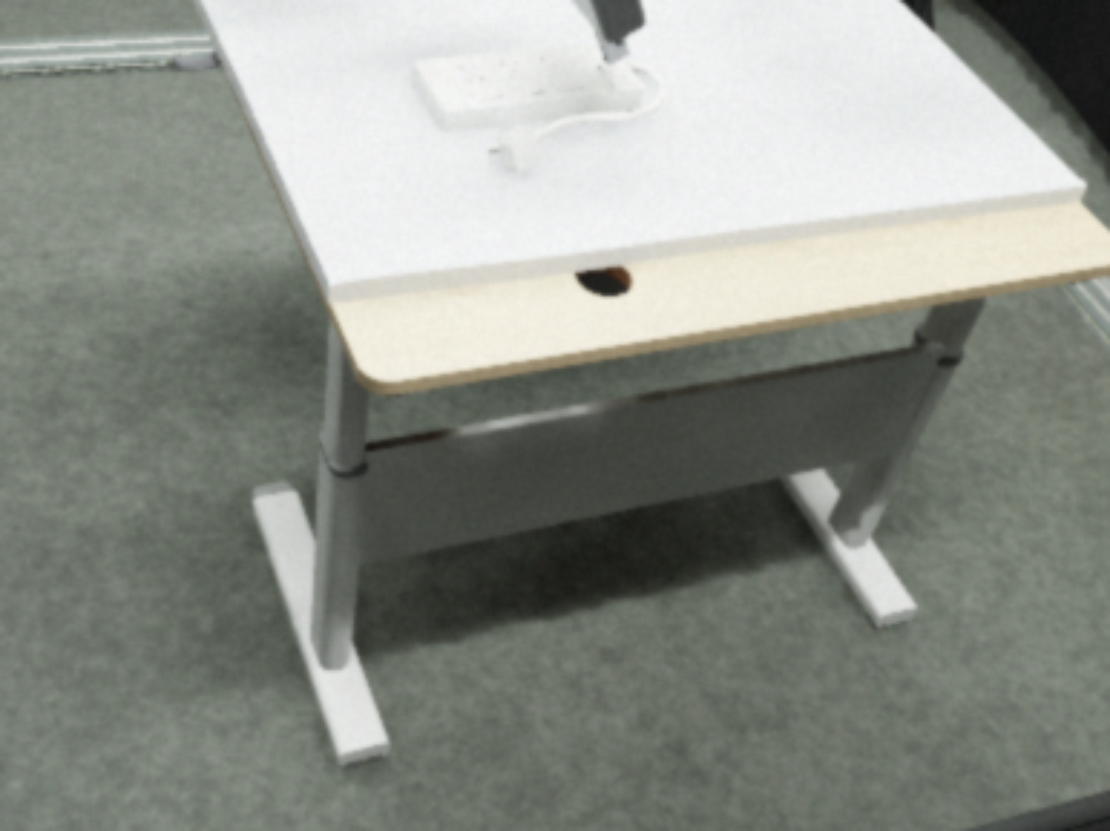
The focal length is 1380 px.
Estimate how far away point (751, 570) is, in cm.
185.7
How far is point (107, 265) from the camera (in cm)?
207.6
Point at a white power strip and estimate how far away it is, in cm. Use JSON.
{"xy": [556, 67], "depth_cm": 137.6}
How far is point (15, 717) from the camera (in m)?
1.554
